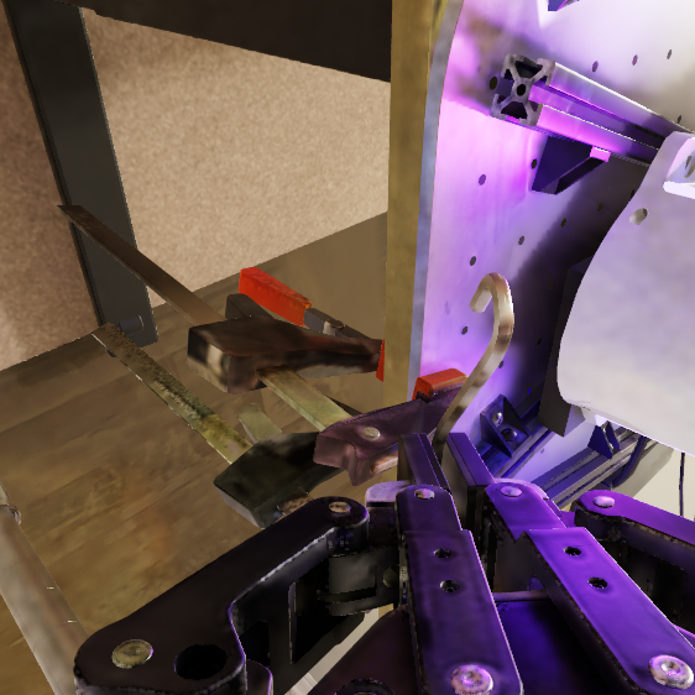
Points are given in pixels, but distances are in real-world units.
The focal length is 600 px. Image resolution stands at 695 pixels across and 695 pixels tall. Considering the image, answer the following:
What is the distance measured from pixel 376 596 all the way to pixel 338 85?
43.38 inches

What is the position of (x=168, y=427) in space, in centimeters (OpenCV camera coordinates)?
(-33.3, 15.2, 116.1)

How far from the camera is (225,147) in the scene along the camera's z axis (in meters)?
1.00

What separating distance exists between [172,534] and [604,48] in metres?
1.22

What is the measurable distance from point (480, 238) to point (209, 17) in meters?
0.27

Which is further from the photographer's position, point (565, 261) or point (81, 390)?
point (81, 390)

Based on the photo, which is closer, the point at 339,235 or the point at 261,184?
the point at 261,184

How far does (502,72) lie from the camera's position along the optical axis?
0.26 metres

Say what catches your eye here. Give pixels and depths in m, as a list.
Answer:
- steel hook (495, 281): 0.114 m

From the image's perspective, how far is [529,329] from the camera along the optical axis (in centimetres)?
37.0

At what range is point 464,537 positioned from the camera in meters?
0.10

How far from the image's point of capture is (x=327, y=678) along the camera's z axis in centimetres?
7.9

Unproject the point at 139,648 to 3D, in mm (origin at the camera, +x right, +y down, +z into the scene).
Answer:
(-28, 40, 81)

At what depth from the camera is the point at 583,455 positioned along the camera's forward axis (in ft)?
1.74

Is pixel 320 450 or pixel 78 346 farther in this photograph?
pixel 78 346

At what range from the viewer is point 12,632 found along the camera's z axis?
1.12 meters

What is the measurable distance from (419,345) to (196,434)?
0.98 meters

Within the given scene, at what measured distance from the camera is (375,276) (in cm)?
136.9
